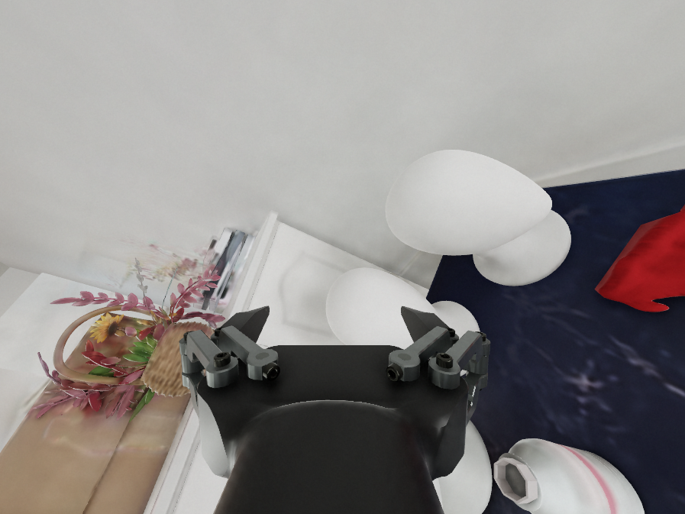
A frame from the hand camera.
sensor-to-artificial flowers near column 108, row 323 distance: 53.1 cm
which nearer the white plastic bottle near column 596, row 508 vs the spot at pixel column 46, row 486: the white plastic bottle near column 596, row 508
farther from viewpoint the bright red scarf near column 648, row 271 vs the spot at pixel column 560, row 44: the spot at pixel column 560, row 44
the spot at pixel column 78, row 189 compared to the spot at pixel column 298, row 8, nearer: the spot at pixel column 298, row 8
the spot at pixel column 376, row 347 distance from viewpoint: 10.4 cm
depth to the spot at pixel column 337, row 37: 36.9 cm
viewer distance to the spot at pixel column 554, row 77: 38.1 cm
